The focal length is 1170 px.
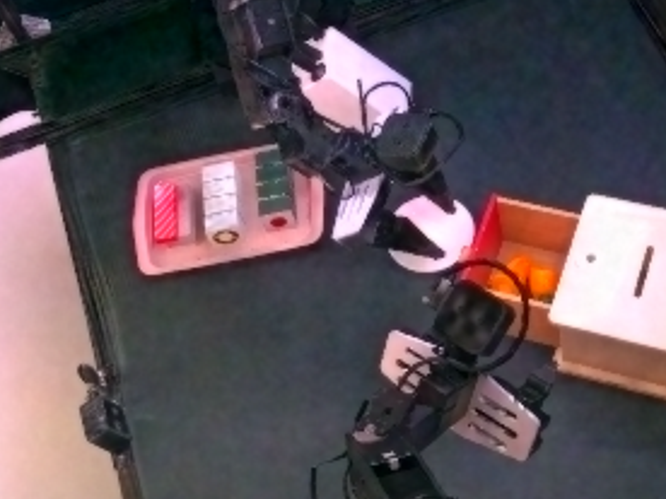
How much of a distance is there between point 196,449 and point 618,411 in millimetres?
439

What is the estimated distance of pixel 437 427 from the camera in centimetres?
91.8

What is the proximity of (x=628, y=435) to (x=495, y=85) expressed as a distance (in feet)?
1.539

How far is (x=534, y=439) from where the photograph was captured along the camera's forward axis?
925 mm

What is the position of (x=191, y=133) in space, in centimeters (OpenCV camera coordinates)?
(-17.3, -14.3, 145.7)

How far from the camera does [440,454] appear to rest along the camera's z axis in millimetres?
1180

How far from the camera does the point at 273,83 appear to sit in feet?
3.570

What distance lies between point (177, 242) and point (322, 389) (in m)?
0.259

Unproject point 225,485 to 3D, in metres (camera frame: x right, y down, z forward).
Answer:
(-0.109, 0.242, 1.212)

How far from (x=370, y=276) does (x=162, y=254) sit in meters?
0.249

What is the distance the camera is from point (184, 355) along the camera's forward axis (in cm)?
129.9

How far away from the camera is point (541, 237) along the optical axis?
1233 millimetres

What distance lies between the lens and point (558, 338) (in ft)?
3.866

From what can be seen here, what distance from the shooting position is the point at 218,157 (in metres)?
1.411
